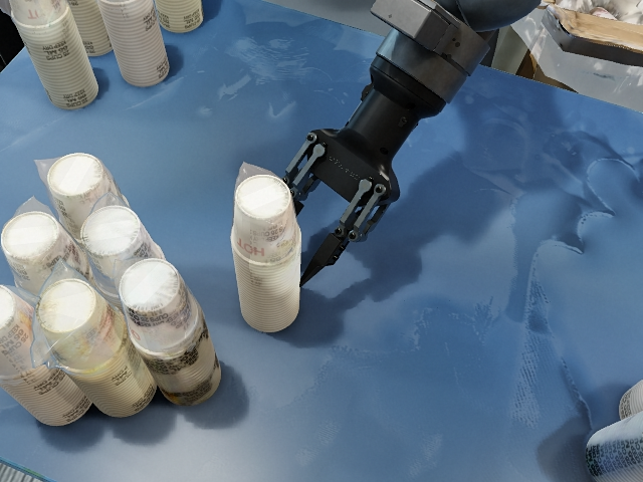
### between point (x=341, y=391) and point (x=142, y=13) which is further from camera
point (x=142, y=13)

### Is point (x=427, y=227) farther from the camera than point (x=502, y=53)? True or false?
false

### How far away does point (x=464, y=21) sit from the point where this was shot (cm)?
53 cm

